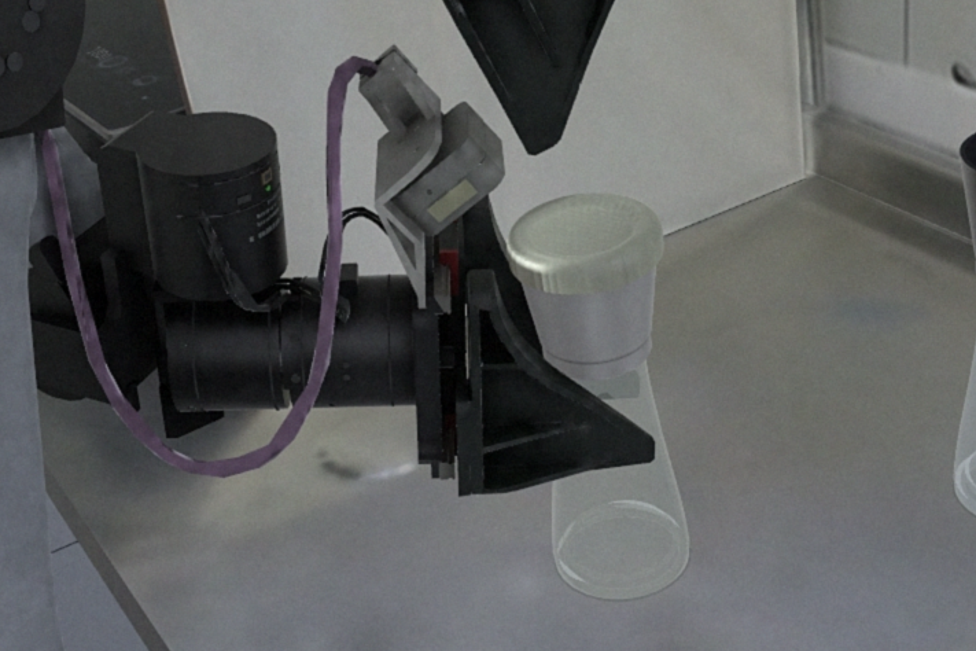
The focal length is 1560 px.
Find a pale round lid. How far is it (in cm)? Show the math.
Position in the image: (555, 245)
Opposite edges: (506, 251), (662, 235)
Size in the image = sqrt((662 - 506)^2 + (251 - 235)^2) = 157 px
Physical size ≈ 6.4 cm
Distance from the camera = focal length * physical size / size in the image = 1560 * 6.4 / 157 = 63.6 cm
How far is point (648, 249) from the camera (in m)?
0.629
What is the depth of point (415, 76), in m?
0.633
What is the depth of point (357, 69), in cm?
61.5
